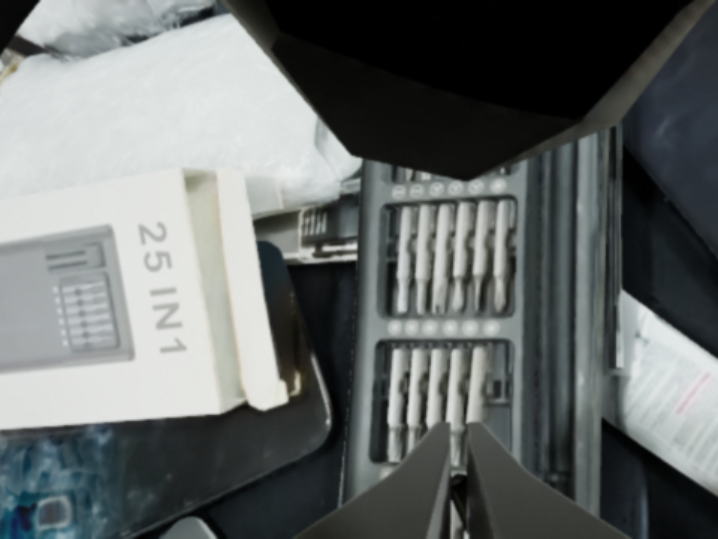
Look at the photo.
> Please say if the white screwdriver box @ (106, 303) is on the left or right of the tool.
left
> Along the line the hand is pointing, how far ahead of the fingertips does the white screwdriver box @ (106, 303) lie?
approx. 2.7 inches
